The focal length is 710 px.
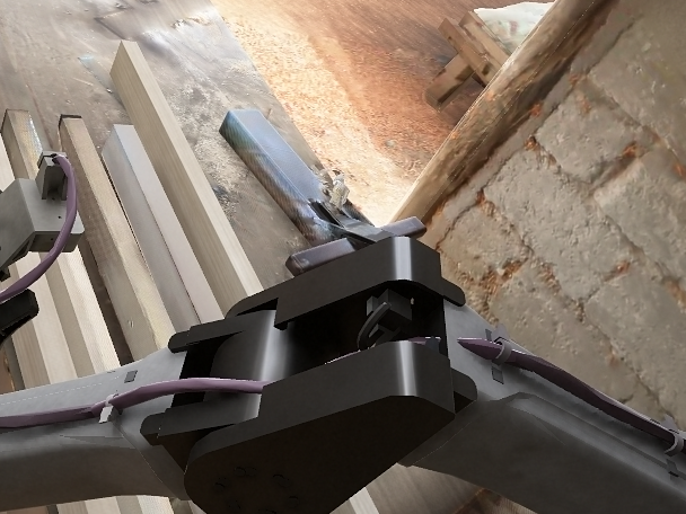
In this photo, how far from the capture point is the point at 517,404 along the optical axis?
29.4 centimetres

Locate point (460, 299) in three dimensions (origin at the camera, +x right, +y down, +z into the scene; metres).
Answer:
(0.050, 0.018, 0.315)

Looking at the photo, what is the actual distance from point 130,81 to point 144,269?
367 millimetres

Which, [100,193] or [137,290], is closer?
[137,290]

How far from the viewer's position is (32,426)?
336 millimetres

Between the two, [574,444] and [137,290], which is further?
[137,290]

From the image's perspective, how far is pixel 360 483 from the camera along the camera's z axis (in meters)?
0.290

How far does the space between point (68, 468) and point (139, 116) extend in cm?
68.0

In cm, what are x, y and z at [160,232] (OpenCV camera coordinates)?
(-19.9, -2.6, 76.0)

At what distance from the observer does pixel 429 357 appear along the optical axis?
0.272m

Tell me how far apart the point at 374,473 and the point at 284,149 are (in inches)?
30.70

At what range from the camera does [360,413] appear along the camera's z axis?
262 millimetres

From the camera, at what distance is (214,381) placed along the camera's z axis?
30.3 centimetres

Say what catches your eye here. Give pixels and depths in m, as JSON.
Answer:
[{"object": "hand plane", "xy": [275, 173], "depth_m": 0.982}]

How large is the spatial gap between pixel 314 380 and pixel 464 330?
2.66 inches

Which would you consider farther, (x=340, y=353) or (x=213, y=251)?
(x=213, y=251)

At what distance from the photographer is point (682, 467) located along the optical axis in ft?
1.087

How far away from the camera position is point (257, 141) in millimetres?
1000
